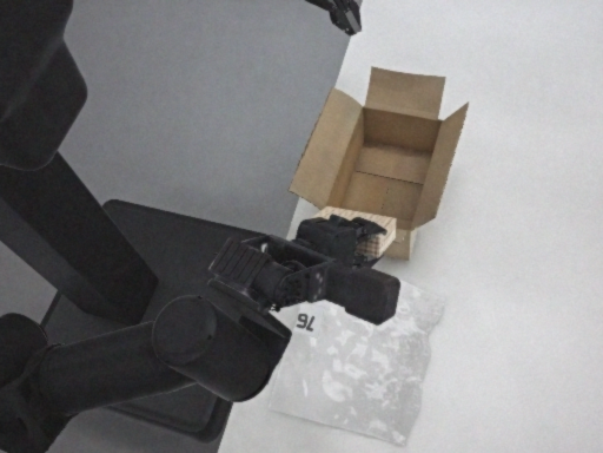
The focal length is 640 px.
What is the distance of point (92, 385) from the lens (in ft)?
2.167

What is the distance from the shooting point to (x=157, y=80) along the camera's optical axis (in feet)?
8.050

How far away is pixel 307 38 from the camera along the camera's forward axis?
2450 millimetres

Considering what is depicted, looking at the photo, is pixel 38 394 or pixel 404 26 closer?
pixel 38 394

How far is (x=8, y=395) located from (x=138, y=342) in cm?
14.0

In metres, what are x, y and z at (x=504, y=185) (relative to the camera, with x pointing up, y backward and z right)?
(0.071, -1.126, 0.355)

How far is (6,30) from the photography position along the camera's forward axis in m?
0.755

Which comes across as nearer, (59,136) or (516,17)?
(59,136)

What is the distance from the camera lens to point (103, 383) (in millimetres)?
657

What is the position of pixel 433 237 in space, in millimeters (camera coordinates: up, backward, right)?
(-19, -1096, 225)

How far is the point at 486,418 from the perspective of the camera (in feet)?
3.097

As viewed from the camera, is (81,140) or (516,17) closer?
(516,17)

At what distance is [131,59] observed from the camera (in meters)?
2.528

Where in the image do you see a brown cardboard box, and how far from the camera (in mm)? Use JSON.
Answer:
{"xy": [416, 150], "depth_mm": 1178}

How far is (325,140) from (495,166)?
0.320 metres

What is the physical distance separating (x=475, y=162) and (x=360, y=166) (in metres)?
0.204

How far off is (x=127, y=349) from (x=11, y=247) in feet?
2.864

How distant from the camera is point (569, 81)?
1.215m
